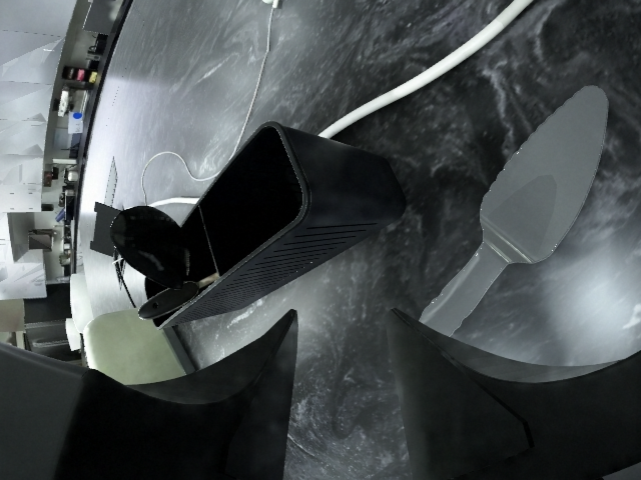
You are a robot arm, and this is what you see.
Between the white power cord located at 468,49 and the black utensil holder located at 244,230, my fingertips are closest to the black utensil holder.
The lateral correction needed for the black spoon located at 137,232 is to the left.
The forward distance from the fingertips along the gripper's axis to the black spoon located at 137,232 is 47 millimetres.
The estimated depth of the spot at pixel 460,270 from the camera is 205 millimetres.
The straight-line distance between the gripper tips and the spot at pixel 543,309 is 138 millimetres.
The lateral move that lines the hand up with the grey serving utensil located at 545,207 is 130 millimetres to the right.
The horizontal offset in the image from the tool tip to the spot at pixel 460,270 is 87 millimetres to the right.
